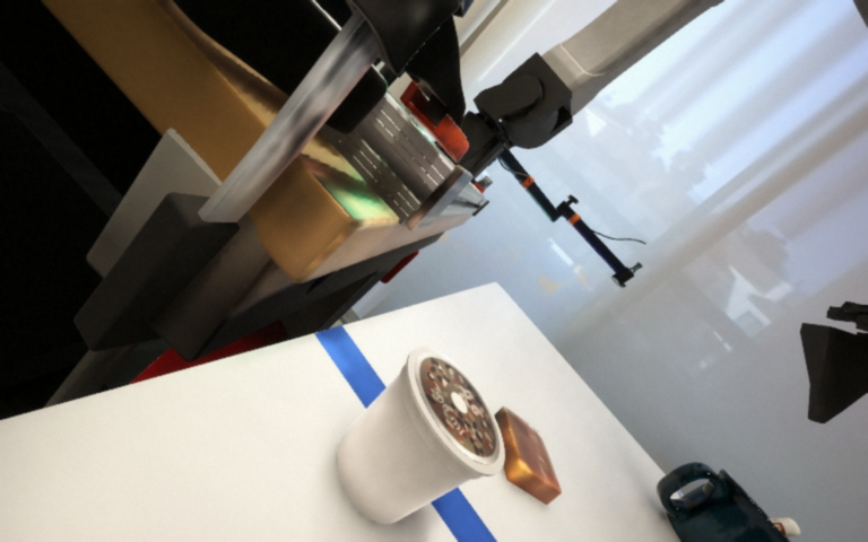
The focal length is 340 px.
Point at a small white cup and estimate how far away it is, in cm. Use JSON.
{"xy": [465, 443], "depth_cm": 10.5}
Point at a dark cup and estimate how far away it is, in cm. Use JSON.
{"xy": [738, 519], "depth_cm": 37.6}
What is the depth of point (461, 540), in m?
0.14
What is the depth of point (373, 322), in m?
0.21
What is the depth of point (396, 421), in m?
0.11
